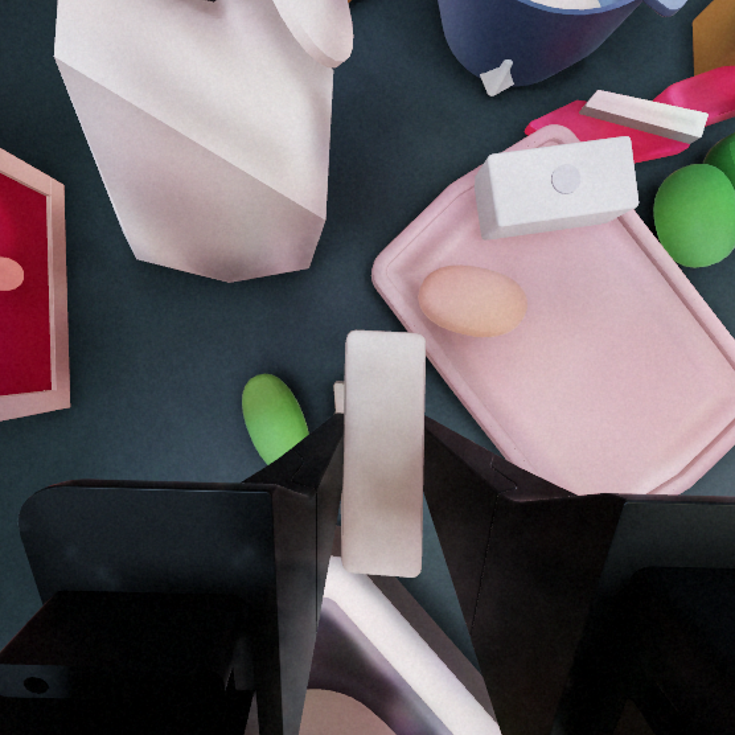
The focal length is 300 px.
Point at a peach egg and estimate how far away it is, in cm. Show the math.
Location: (495, 313)
Opposite edges: (420, 287), (526, 314)
Size in pixels = √((526 - 420)² + (314 - 287)²) = 109 px
Real size ≈ 5.7 cm
Distance from the camera = focal length · real size / size in pixels = 300 · 5.7 / 109 = 15.7 cm
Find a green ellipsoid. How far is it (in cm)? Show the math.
Location: (711, 198)
Opposite edges: (684, 166), (709, 265)
Size in pixels = √((709 - 684)² + (265 - 166)²) = 102 px
Real size ≈ 5.8 cm
Distance from the camera = focal length · real size / size in pixels = 300 · 5.8 / 102 = 17.1 cm
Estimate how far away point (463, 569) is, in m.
0.067
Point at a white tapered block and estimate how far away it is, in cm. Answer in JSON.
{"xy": [138, 58], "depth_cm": 7.2}
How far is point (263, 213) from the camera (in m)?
0.115
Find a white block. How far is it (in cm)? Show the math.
Location: (554, 173)
Opposite edges: (550, 146), (561, 229)
Size in pixels = √((561 - 550)² + (229 - 146)²) = 84 px
Real size ≈ 4.5 cm
Distance from the camera = focal length · real size / size in pixels = 300 · 4.5 / 84 = 16.1 cm
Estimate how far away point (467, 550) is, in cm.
6.6
